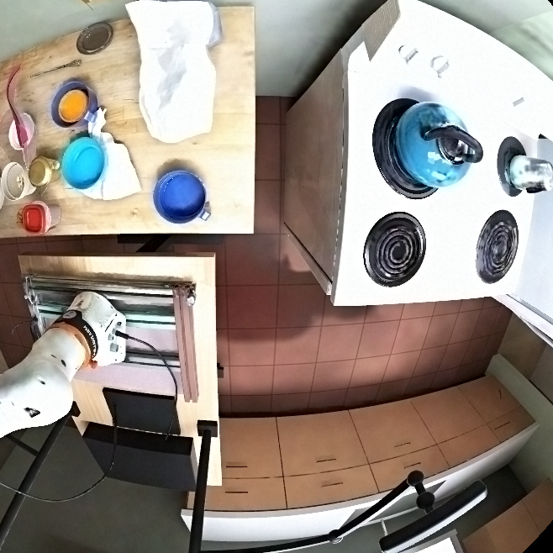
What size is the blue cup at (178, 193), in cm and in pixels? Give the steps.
Actual span ≈ 10.9 cm
Edges: (174, 170), (185, 223)
Apparent span = √((185 - 174)² + (223 - 170)²) = 54 px
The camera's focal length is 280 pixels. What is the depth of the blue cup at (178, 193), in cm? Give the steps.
Distance = focal length · actual span / apparent span = 280 · 10.9 / 54 = 56.5 cm
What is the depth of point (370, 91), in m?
0.491
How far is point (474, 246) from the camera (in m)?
0.613
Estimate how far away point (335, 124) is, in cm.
60.3
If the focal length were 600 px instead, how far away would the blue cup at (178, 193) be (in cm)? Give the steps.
Distance = focal length · actual span / apparent span = 600 · 10.9 / 54 = 121.1 cm
